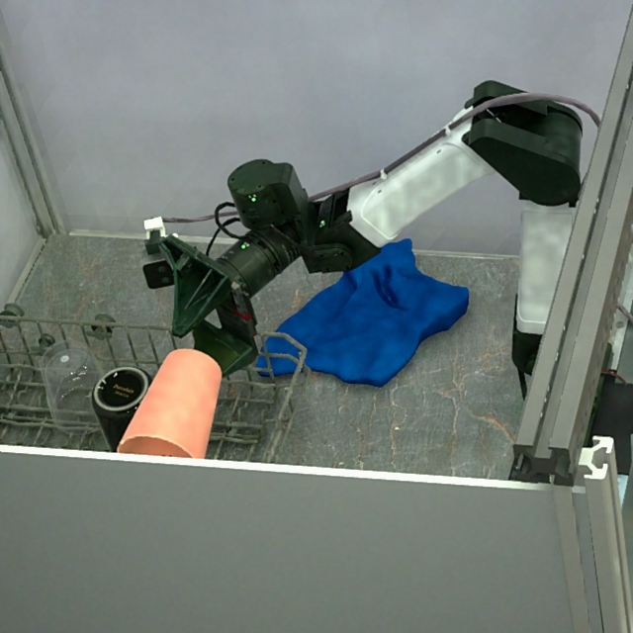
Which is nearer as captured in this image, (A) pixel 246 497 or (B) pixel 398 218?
(A) pixel 246 497

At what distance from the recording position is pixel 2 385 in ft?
8.791

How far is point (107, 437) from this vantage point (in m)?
2.469

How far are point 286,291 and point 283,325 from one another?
0.275 feet

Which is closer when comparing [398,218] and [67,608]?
[67,608]

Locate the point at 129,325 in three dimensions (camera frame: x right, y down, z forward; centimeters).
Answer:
(-22.7, 1.1, 257.2)

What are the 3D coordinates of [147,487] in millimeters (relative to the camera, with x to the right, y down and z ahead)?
(-98, 99, 1238)

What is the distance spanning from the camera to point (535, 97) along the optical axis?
2155mm

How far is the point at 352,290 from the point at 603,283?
150.2 centimetres

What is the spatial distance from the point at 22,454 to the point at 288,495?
163 mm

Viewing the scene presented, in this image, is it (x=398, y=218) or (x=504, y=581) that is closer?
(x=504, y=581)

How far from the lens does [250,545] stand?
124.9cm

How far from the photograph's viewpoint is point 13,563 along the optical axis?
132.5 cm

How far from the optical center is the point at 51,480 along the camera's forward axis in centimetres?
125.8

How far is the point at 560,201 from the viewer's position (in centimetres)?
219.5

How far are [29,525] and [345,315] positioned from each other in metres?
1.359

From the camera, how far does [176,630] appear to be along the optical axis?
1.327 metres

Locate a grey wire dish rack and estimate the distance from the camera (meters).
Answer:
(15, 313), 2.630 meters
